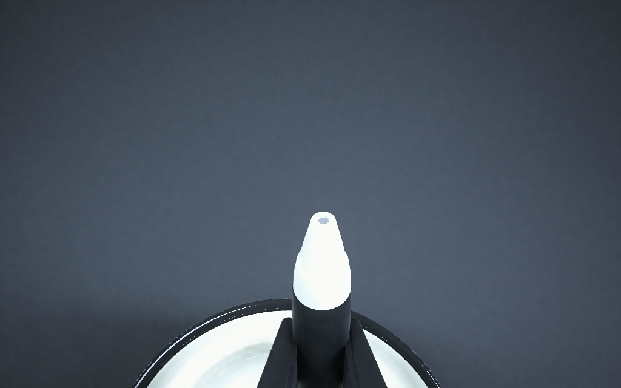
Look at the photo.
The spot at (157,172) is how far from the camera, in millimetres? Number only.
301
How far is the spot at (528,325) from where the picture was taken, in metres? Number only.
0.297
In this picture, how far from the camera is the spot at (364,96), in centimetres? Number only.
31.4
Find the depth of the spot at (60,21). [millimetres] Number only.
313
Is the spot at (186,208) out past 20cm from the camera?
Yep.
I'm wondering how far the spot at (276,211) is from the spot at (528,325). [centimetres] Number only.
11.1
